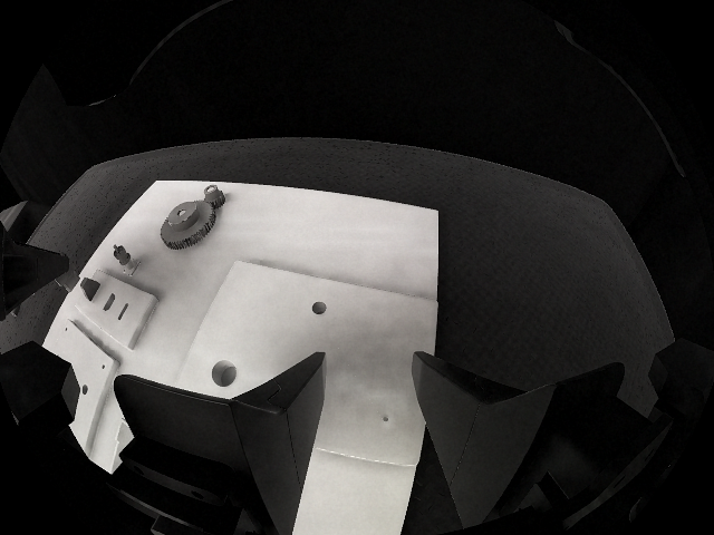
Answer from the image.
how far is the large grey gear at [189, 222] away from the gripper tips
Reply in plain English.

21 centimeters away.

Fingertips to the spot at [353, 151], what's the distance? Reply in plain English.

29 centimeters.

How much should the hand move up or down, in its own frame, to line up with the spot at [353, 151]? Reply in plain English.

Move 17 centimeters up.

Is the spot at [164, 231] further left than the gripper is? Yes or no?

Yes.

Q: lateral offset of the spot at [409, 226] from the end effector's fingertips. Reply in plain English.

Roughly 5 centimeters to the right.

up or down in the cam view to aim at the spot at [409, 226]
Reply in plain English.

I'd say up.

